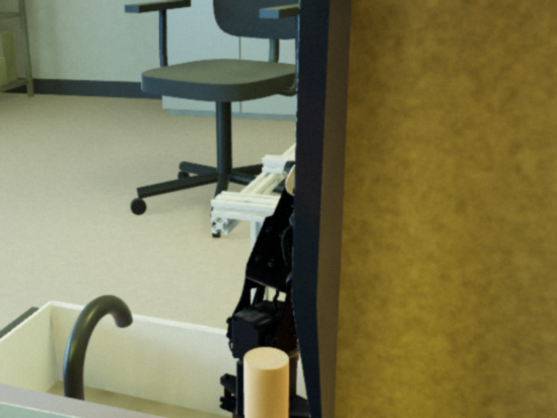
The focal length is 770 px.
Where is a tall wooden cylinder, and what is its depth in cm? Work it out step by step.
Location: (267, 368)
Edge pixels: (244, 392), (288, 392)
Apparent size = 288 - 244 = 44 px
Actual size ≈ 2.9 cm
Distance = focal length * actual size / apparent size = 770 * 2.9 / 44 = 50.8 cm
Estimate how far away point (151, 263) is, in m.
2.285
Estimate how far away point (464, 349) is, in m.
0.378
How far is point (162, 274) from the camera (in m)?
2.205
